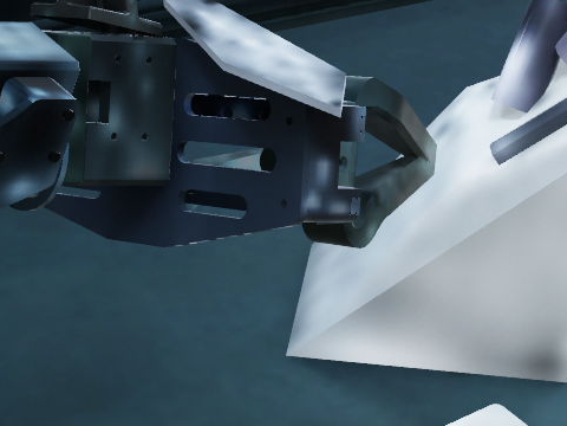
The depth at the point at (x=103, y=226) is 35.7 inches.
The straight-line distance between the toy knife at (x=532, y=63) and the point at (x=306, y=352) is 5.6 inches.
From the lens, the toy knife at (x=532, y=63) is about 42.2 inches away.
The segment joining the point at (x=106, y=192) and the point at (x=178, y=243) has a length of 1.5 inches.
